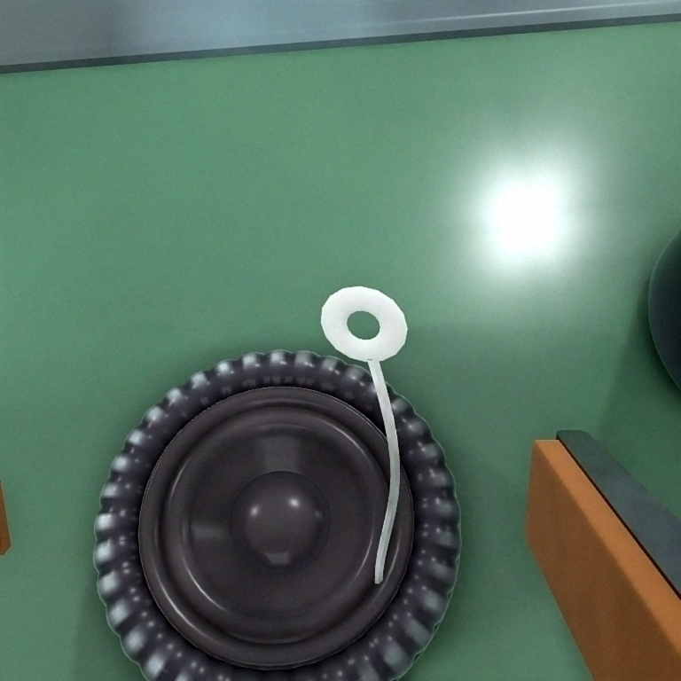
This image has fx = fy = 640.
The ribbed round cap located at [304, 470]: less than 8 centimetres from camera? Answer: no
Tell me how far into the scene the point at [191, 378] sits, measured from the camera. (Unit: centimetres) Don't use digits. Answer: eleven centimetres
Which sits closer to the camera, the point at [552, 250] or the point at [376, 675], in this frame? Answer: the point at [376, 675]
Does the point at [138, 658] fall at a range of less than 20 centimetres from the camera? Answer: yes
Distance, the point at [138, 658] to the ribbed round cap located at [304, 470] in centimetres? Don't use digits. Answer: four centimetres
Please tell me the depth of the point at [317, 122] as seen from the camera. (Unit: centimetres) Don't use digits. Answer: seventeen centimetres
closer one? the point at [325, 390] / the point at [474, 389] Answer: the point at [325, 390]
